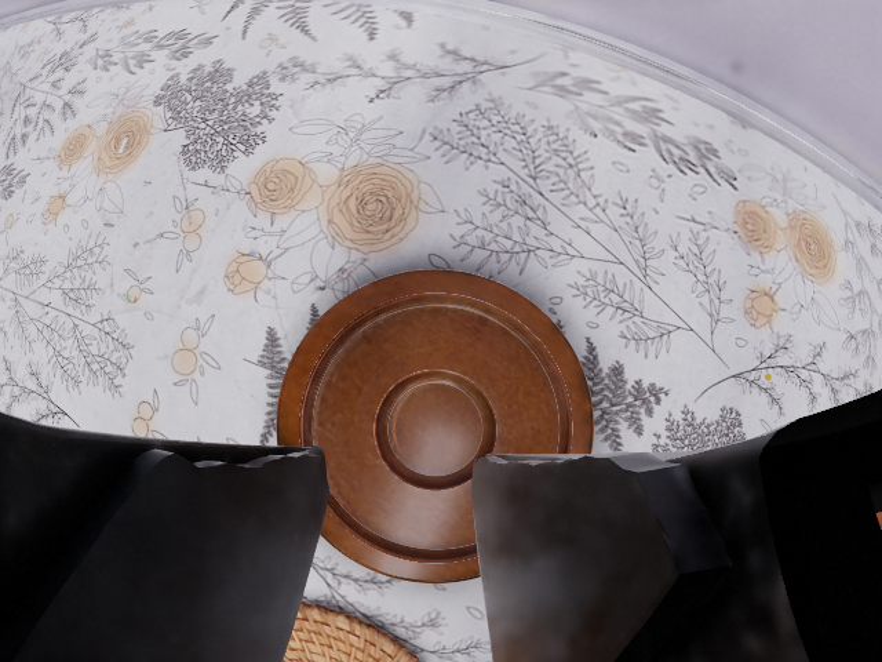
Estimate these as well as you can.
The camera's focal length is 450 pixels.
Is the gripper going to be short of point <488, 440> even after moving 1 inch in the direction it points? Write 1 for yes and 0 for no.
1
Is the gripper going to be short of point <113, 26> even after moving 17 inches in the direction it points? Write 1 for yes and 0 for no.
0
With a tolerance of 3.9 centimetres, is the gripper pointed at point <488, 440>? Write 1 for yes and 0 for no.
0
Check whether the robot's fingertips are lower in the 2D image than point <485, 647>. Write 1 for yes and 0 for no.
0.
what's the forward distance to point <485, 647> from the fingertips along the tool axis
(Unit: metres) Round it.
0.01 metres from the fingertips.
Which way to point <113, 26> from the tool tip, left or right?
Looks like left.
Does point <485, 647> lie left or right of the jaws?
Point <485, 647>? right.
